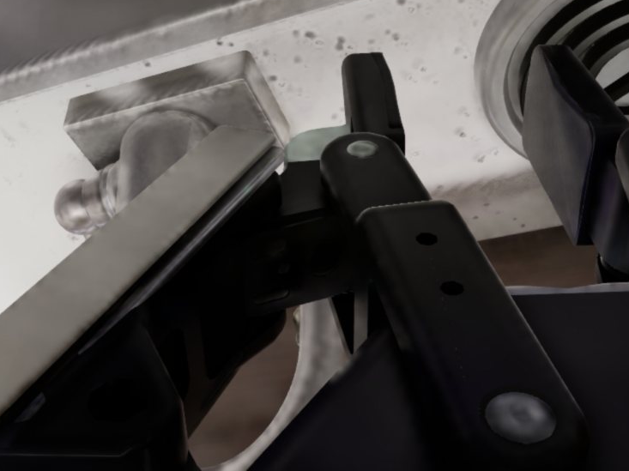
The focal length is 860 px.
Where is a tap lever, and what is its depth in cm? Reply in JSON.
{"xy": [83, 204], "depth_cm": 37.5}
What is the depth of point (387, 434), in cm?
8.1
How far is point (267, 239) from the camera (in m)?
0.119
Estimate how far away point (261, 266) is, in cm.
12.1
